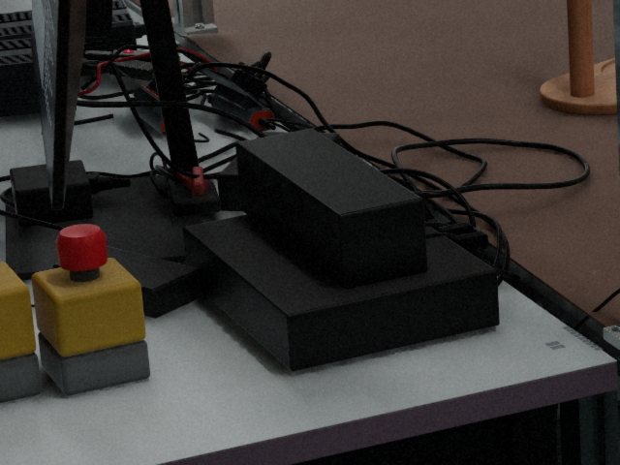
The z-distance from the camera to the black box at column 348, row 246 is 1.89 m.
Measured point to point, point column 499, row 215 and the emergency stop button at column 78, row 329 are 0.48 m apart.
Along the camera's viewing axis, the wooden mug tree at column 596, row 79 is 2.52 m out.
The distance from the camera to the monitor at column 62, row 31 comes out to 1.96 m.
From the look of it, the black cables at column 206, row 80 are 2.68 m from the camera.
